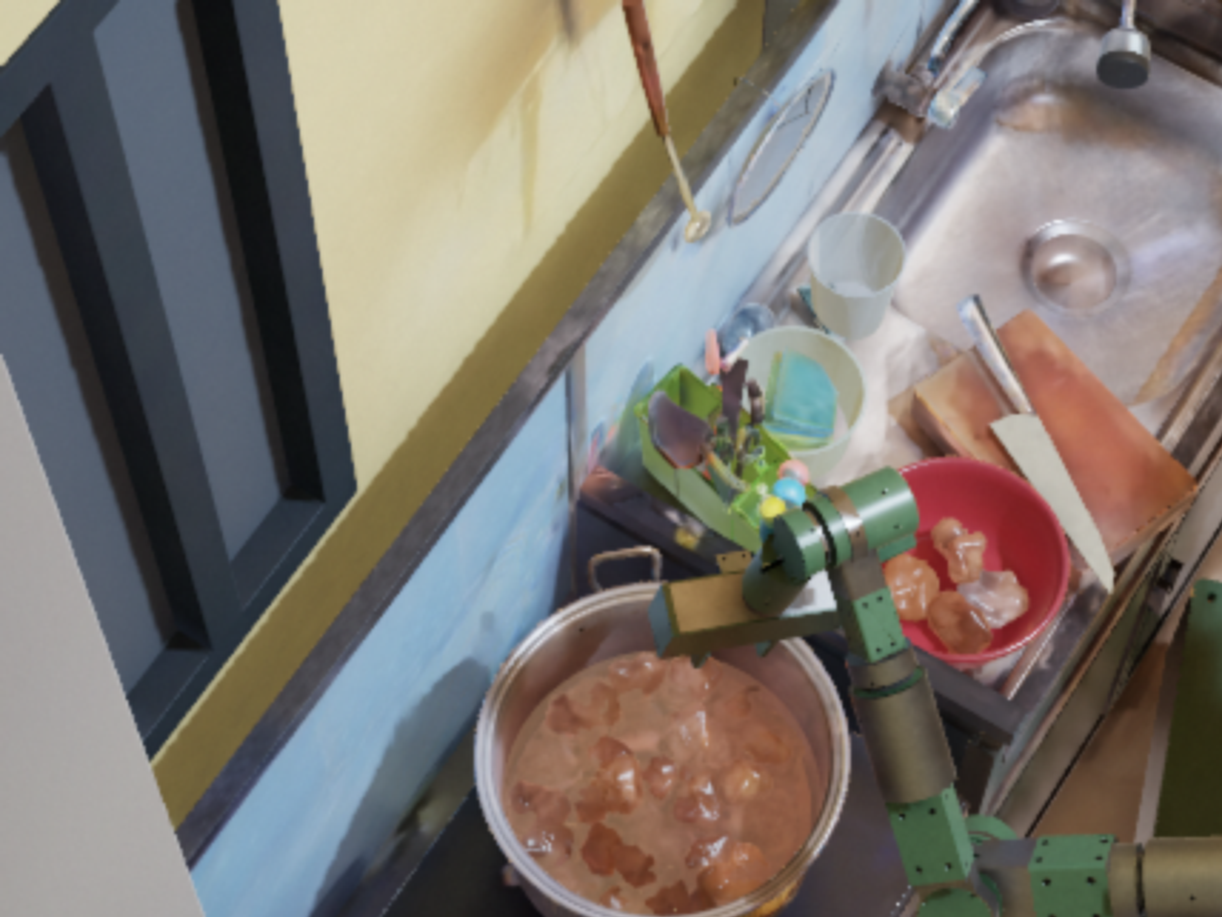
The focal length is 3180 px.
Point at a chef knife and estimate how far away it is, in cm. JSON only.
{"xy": [1020, 441], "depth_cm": 286.2}
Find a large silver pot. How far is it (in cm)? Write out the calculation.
Pixel: (795, 795)
Endpoints: (497, 673), (810, 864)
Apparent size = sqrt((810 - 497)**2 + (864 - 673)**2) = 367 px
True size ~ 30.2 cm
Depth = focal length * true size / apparent size = 3180 * 30.2 / 367 = 261.7 cm
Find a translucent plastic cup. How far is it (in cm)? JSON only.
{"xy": [852, 261], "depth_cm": 298.1}
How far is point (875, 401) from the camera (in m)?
2.953
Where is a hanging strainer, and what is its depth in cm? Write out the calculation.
Pixel: (778, 152)
Endpoints: (727, 222), (830, 68)
Apparent size = sqrt((830 - 727)**2 + (222 - 68)**2) = 185 px
True size ~ 15.9 cm
Depth = focal length * true size / apparent size = 3180 * 15.9 / 185 = 273.3 cm
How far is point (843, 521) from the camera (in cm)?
228.7
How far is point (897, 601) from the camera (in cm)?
283.5
